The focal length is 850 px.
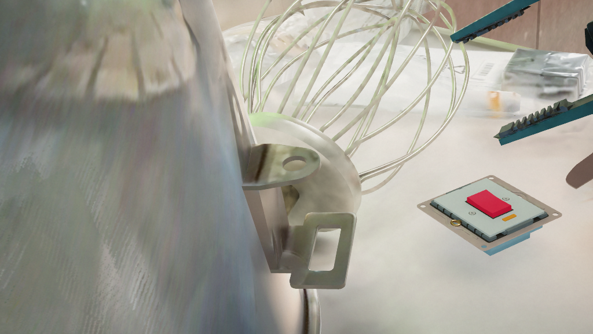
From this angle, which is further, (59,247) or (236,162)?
(236,162)

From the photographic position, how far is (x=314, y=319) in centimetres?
55.3

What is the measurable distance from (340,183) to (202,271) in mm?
247

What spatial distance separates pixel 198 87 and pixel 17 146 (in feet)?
0.332

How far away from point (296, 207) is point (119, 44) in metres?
0.365

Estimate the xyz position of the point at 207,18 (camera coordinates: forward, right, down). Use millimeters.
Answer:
(419, -44, -73)

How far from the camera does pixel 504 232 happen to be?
0.653 metres

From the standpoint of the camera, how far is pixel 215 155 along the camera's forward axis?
41.7 cm

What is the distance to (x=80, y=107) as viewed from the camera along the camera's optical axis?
0.339m

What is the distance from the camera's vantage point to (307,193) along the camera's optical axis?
677 millimetres

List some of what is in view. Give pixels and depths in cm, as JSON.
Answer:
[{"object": "wire whisk", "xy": [339, 180], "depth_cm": 64.6}, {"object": "grey switch plate", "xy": [527, 222], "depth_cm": 66.0}]

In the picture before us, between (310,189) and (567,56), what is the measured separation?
40.0 centimetres

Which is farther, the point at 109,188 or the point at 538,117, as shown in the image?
the point at 538,117

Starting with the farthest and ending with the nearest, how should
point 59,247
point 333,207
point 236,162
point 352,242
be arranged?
1. point 333,207
2. point 352,242
3. point 236,162
4. point 59,247

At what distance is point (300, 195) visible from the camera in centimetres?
68.3

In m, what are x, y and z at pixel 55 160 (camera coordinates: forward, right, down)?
(0.336, -0.095, -0.003)

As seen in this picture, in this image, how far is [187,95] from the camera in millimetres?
391

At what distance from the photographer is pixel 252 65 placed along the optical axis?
28.39 inches
